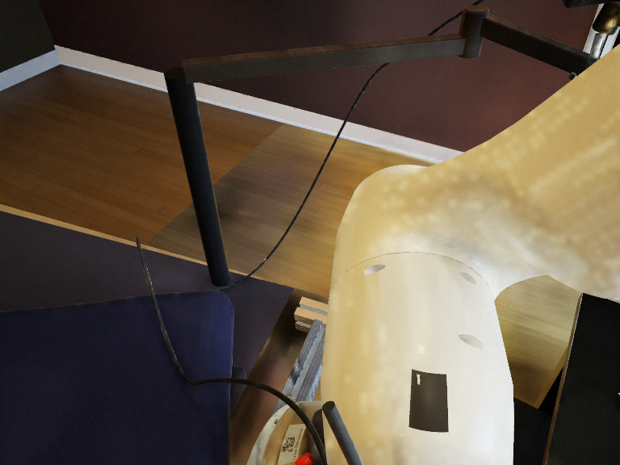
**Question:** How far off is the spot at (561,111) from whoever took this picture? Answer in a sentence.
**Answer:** It's about 8.7 inches away.

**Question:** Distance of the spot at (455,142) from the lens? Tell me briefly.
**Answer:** Somewhere near 97.3 inches.

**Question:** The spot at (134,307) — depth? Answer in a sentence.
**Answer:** It's about 28.3 inches away.

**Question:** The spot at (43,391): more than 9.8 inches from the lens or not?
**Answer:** Yes

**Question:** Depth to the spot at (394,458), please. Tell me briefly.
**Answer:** 8.7 inches, roughly.

